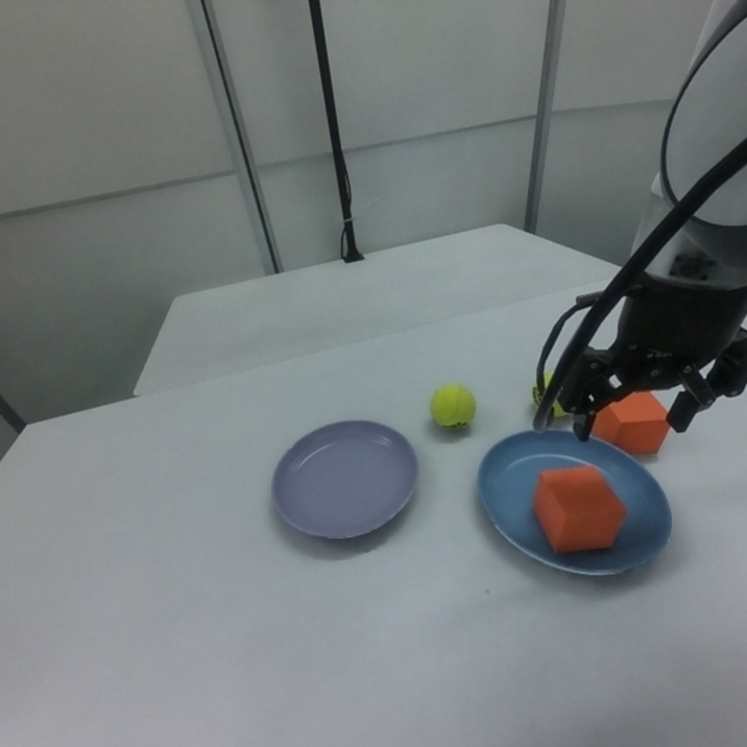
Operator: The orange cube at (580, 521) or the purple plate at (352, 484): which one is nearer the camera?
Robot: The orange cube, it seems.
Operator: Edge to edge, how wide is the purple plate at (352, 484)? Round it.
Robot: I'd put it at 20 centimetres.
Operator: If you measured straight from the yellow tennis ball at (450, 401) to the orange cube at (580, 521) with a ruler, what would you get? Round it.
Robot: roughly 22 centimetres
